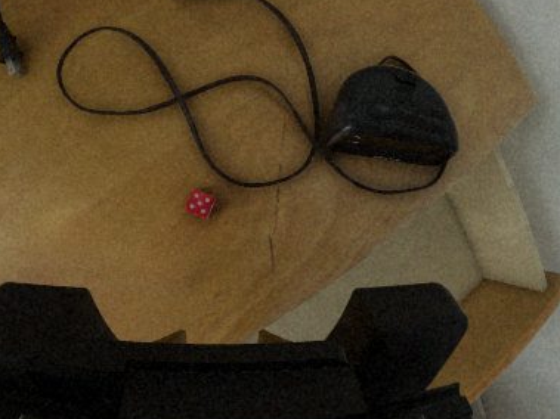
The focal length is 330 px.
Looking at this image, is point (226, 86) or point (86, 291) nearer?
point (86, 291)

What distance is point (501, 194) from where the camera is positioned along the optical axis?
370 millimetres

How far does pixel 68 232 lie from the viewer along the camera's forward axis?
20.5 centimetres

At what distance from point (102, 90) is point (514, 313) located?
1.791 feet

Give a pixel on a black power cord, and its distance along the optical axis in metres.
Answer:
[8,50], 0.176 metres

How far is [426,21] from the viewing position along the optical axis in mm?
258

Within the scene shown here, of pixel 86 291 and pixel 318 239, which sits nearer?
pixel 86 291

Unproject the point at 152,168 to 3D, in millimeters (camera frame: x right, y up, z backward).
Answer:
(-88, 29, -217)

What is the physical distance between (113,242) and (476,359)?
44.0 centimetres

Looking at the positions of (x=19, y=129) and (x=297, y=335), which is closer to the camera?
(x=19, y=129)

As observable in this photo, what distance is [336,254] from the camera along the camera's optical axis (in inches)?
9.32

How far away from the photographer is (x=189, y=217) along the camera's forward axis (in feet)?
0.723

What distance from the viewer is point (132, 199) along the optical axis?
0.214 m

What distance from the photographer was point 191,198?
20.5 centimetres

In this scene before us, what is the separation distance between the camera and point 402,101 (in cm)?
20.5

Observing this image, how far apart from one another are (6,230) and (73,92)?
0.403 ft

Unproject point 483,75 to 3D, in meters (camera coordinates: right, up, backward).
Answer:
(0.204, 0.130, -0.267)

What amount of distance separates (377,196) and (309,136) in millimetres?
69
